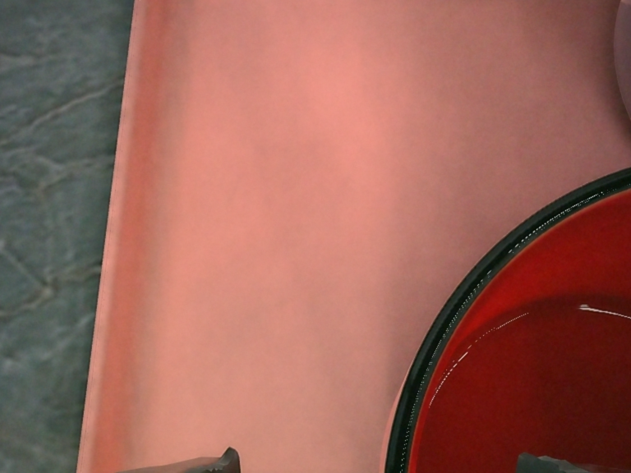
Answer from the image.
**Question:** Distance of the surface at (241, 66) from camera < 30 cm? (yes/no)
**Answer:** Yes.

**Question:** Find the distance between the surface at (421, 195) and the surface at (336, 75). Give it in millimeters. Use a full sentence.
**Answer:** The direct distance between the surface at (421, 195) and the surface at (336, 75) works out to 35 mm.

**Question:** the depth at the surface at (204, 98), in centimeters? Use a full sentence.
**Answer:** The camera is separated from the surface at (204, 98) by 20.5 cm.

